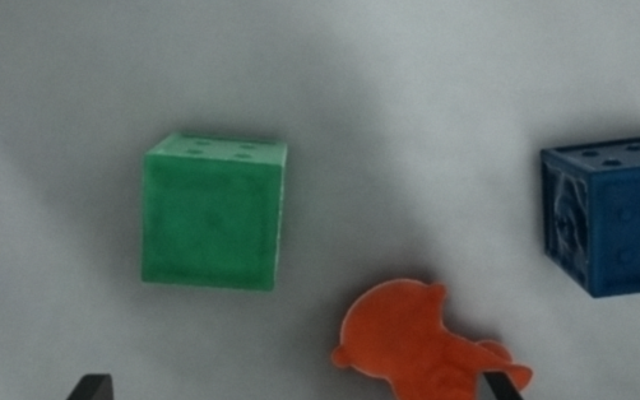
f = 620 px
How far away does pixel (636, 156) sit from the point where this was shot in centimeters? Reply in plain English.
The estimated depth of pixel (636, 156) from the camera is 26.9 centimetres.
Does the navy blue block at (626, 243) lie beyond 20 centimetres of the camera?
Yes
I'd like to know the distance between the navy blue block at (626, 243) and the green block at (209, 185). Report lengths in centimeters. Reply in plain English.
Between the navy blue block at (626, 243) and the green block at (209, 185), the distance is 17.1 centimetres.
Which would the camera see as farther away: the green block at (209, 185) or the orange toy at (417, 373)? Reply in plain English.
As for the green block at (209, 185) and the orange toy at (417, 373), the farther away is the orange toy.
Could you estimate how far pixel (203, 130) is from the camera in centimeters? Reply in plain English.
Pixel (203, 130) sits 29.2 centimetres from the camera.
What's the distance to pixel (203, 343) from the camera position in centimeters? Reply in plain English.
The z-distance from the camera to pixel (203, 343) is 32.2 centimetres.
